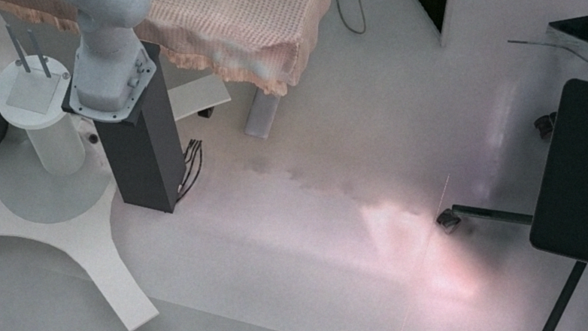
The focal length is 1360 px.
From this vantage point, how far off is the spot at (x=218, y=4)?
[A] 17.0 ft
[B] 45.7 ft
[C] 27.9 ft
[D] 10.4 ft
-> D
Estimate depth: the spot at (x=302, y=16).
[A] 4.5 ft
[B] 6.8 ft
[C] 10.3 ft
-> C
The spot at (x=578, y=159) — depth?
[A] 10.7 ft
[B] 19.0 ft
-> A
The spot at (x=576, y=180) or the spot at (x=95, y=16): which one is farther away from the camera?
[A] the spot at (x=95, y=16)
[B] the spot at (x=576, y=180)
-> B
